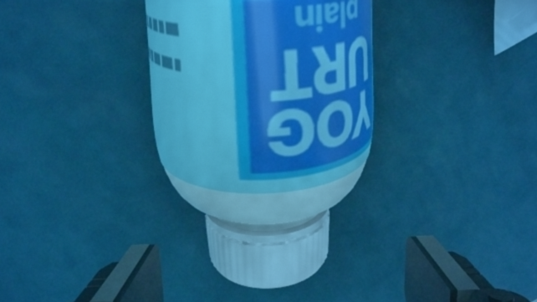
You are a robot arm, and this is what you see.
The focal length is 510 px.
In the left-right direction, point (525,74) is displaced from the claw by 0.10 metres right.
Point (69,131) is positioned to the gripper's left.
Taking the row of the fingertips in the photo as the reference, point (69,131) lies above it.
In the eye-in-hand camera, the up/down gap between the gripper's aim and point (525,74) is 0.05 metres up.
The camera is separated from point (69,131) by 0.18 metres.
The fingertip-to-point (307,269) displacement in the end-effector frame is 0.01 metres right, 0.01 metres down and 0.01 metres forward.
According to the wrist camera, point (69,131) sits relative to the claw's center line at 0.03 metres up.
